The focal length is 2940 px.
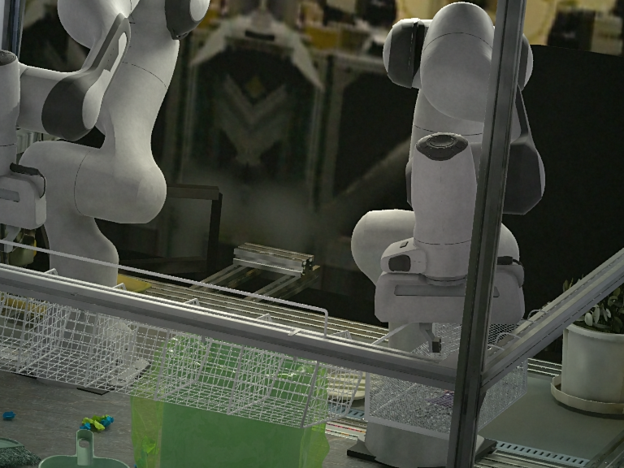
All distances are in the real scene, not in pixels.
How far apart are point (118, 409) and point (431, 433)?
0.974 meters

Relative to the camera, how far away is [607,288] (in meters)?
4.276

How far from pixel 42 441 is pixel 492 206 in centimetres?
108.7

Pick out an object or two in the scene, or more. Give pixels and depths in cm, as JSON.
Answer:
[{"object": "white round container", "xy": [612, 408], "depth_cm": 490.1}, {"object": "white mesh basket", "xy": [385, 421], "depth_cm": 385.9}, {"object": "white wire basket", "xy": [202, 339], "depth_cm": 391.7}]

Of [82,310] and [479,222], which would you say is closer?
[479,222]

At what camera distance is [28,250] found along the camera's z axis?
5.366 meters

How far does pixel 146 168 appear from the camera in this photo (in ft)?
15.373

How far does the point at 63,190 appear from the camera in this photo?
4712mm

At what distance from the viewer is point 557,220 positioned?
6140 millimetres

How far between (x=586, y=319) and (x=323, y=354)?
44.82 inches

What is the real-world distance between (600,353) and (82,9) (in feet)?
3.437

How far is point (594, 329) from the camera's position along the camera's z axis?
193.05 inches

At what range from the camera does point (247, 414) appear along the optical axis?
3898 millimetres

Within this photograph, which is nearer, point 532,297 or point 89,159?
point 89,159

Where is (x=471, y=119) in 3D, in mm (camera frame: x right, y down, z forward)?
(225, -161, 4156)

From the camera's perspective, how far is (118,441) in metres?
4.536

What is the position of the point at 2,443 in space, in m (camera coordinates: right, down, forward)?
(-0.469, 0.317, 4.458)

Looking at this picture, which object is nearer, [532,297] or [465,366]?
[465,366]
